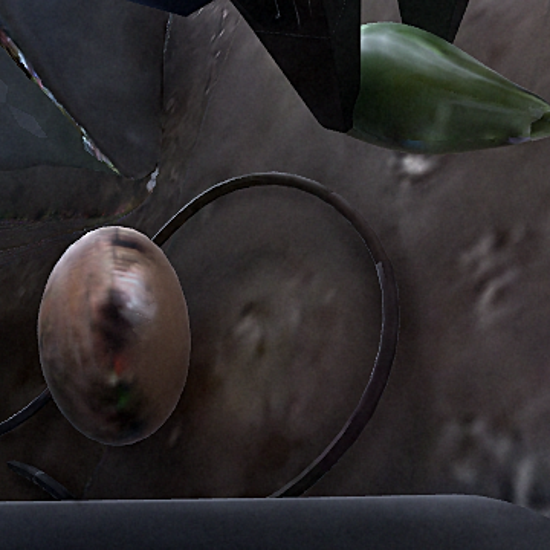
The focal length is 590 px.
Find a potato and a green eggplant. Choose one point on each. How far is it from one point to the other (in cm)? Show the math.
Potato: at (115, 281), depth ≈ 18.7 cm
Green eggplant: at (423, 101), depth ≈ 14.4 cm
Offset in the image plane ≈ 9.7 cm
Depth offset = 18.7 - 14.4 = 4.3 cm
Total distance = sqrt(offset in the image plane^2 + depth offset^2) = sqrt(9.7^2 + 4.3^2) = 10.6 cm
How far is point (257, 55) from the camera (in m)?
0.275
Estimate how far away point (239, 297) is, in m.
0.233
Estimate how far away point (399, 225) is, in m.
0.199
